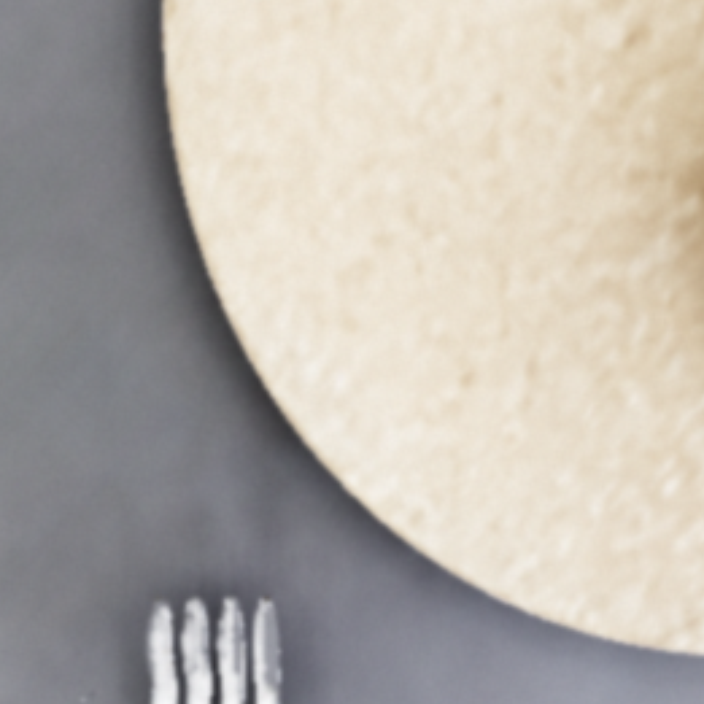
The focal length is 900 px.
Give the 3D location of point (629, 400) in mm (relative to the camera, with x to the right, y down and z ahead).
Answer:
(40, 8, 136)

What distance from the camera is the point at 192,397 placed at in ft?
0.456

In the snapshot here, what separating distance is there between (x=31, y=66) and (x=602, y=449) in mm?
100

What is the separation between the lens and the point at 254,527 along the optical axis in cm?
14.3

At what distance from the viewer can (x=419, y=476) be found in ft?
0.439

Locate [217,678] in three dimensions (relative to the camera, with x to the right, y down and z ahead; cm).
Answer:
(-2.3, 5.5, 14.5)

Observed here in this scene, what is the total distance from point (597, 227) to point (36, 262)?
3.23 inches

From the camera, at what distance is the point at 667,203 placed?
5.21 inches

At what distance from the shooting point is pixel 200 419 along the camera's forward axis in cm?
14.0

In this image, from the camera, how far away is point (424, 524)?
13.5 cm

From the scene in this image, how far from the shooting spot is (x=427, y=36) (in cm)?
12.6

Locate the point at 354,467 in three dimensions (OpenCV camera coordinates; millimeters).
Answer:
(0, 18, 133)

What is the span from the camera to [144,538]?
5.56 inches

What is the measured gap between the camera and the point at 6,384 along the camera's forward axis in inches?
5.35

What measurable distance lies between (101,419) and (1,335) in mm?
20
